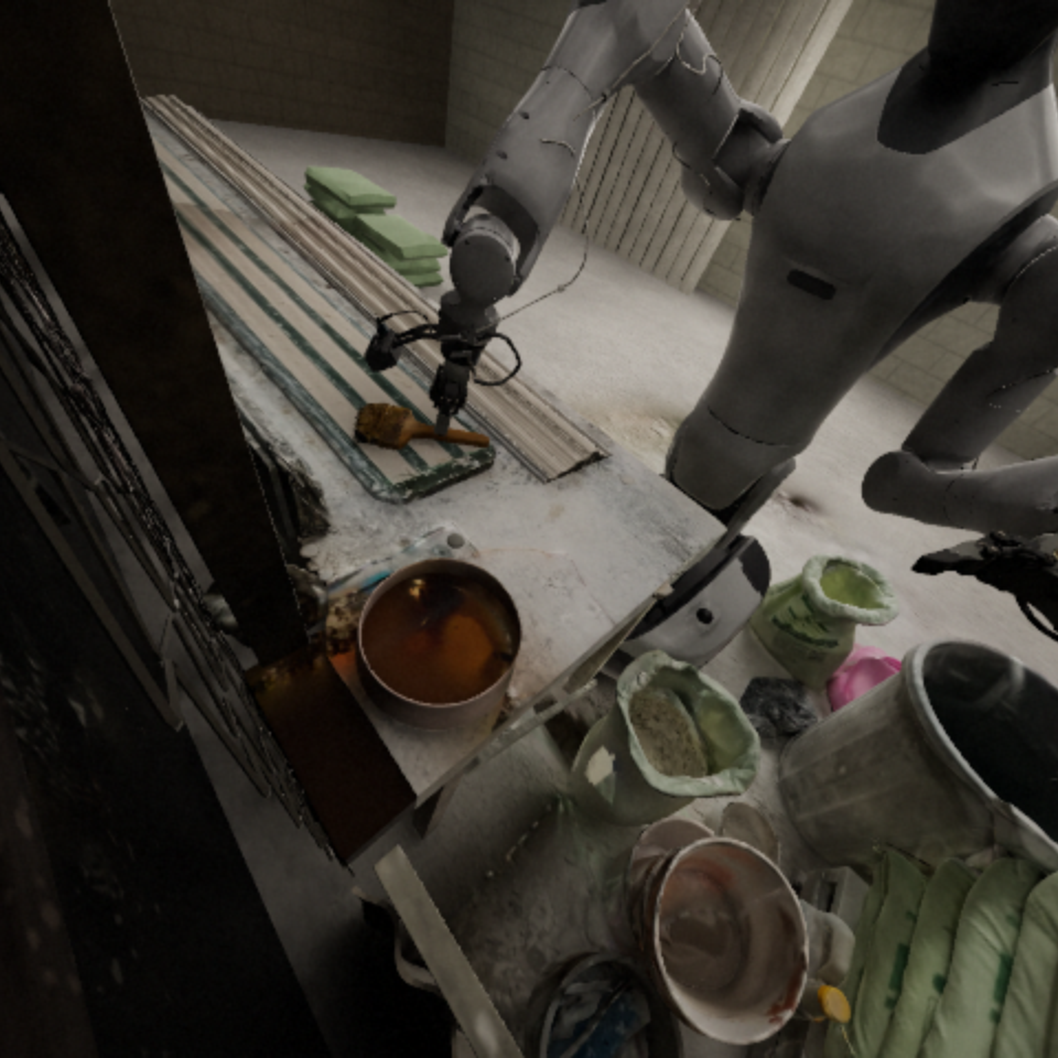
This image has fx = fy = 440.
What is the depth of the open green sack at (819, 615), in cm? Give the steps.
Actual span ≈ 45.3 cm
Edge pixels: (778, 661), (867, 564)
Apparent span = √((867 − 778)² + (661 − 564)²) = 132 px
Depth = focal length × actual span / apparent span = 440 × 45.3 / 132 = 151.0 cm
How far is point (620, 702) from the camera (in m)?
0.907
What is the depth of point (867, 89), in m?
0.553
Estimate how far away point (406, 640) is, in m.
0.468
